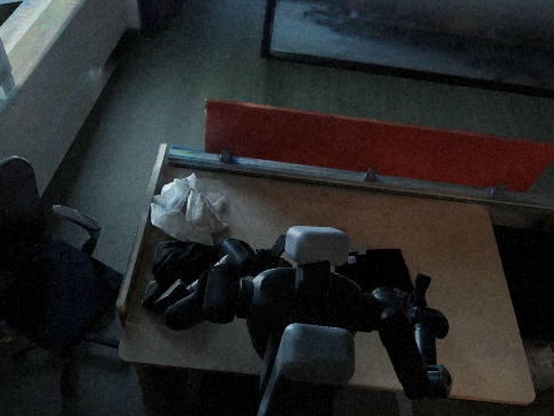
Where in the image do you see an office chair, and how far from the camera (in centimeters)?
(5, 213), 185.1 centimeters

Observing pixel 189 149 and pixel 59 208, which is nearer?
pixel 59 208

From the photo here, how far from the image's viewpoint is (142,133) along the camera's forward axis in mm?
3418

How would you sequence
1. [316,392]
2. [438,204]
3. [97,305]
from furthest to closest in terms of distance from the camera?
[438,204]
[97,305]
[316,392]

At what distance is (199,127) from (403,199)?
5.712 feet

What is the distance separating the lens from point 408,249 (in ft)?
7.097

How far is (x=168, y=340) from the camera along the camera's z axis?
1780mm

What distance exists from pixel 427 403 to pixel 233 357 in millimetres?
1263

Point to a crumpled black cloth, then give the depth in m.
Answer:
[160,256], 1.925 m

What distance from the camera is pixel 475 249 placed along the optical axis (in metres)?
2.208

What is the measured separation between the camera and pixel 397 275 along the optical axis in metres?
2.067

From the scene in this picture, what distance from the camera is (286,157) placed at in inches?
88.87

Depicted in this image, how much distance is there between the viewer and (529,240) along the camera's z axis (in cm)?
243.5

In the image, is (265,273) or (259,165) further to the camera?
(259,165)

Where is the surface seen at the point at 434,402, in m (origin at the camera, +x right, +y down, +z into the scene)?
(0.800, 0.988, 2.516)

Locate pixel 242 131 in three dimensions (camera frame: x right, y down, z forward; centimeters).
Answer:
(-15.2, -33.4, 214.8)

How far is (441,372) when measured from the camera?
1438mm

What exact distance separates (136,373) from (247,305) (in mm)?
1425

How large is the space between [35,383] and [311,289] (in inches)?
70.45
